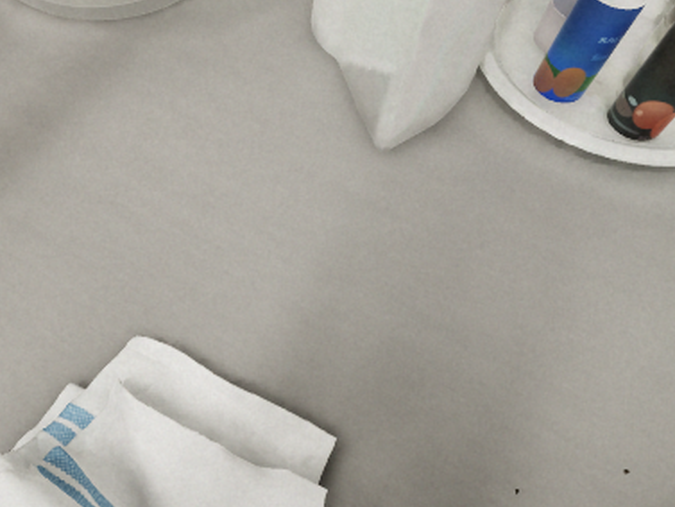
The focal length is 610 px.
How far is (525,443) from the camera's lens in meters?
0.375

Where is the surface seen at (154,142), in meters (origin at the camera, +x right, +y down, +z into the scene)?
(-0.140, -0.084, 0.442)

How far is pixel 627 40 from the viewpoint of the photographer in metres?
0.572

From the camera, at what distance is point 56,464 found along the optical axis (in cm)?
26.7

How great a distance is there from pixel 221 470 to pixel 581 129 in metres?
0.380

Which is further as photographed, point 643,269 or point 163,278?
point 643,269

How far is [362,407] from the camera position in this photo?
0.368 m

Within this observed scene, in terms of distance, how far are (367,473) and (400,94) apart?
24.1 cm

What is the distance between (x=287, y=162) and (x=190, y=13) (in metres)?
0.185

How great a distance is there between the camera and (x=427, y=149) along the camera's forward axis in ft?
1.568

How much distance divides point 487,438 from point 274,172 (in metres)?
0.223

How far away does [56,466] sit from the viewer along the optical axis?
0.875 ft

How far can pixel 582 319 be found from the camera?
1.388 ft

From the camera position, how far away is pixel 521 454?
371 mm

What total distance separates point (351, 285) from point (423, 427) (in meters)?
0.097

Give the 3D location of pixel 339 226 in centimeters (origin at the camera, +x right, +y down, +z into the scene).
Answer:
(-0.2, -1.9, 43.0)

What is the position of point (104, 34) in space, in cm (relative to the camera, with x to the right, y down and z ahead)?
(-20.2, -18.8, 49.2)

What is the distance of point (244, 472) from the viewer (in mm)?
300

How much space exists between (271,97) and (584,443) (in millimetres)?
319

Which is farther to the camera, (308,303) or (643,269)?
(643,269)
